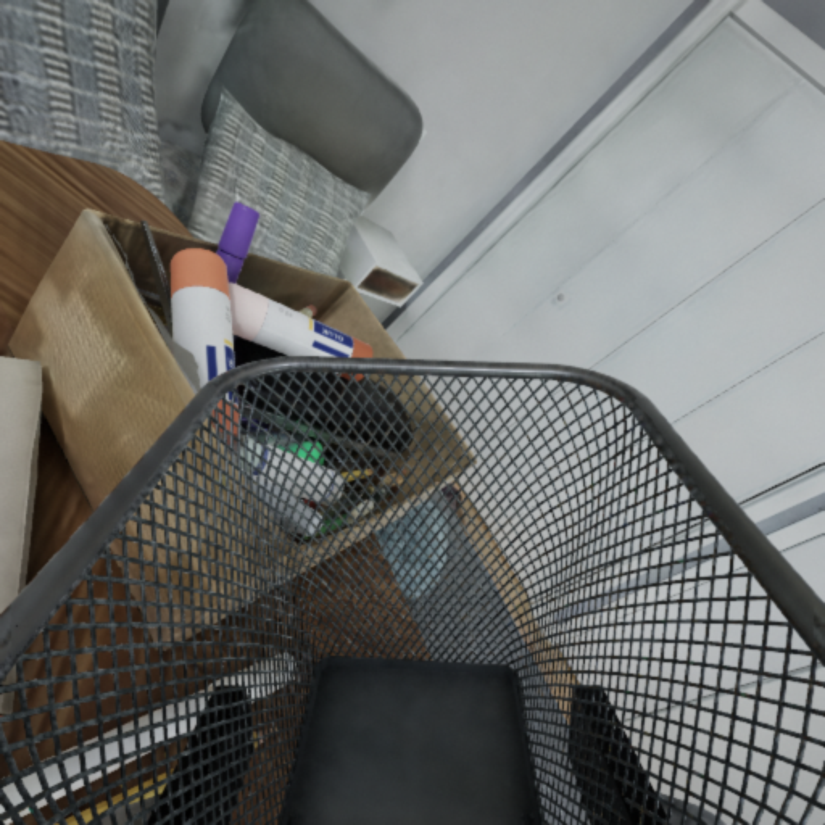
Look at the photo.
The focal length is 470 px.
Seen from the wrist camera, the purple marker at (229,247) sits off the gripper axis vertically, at 134 mm up.
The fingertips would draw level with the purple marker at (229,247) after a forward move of 191 mm.
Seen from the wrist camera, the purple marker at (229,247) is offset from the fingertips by 110 mm to the left.
